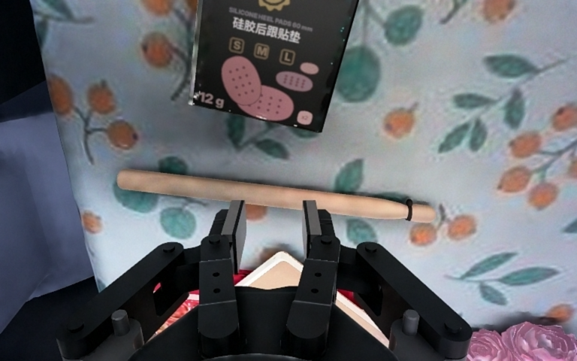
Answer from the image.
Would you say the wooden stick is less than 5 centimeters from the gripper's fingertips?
No.
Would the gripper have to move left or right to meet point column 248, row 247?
Left.
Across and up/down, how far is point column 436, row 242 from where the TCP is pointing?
12.6 centimeters right, 7.2 centimeters down.
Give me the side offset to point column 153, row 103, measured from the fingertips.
8.5 centimeters left.
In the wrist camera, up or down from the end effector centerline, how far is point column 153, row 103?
4.0 centimeters up.
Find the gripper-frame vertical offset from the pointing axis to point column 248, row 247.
8.3 centimeters down.
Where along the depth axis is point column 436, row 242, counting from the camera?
33.0 centimeters.
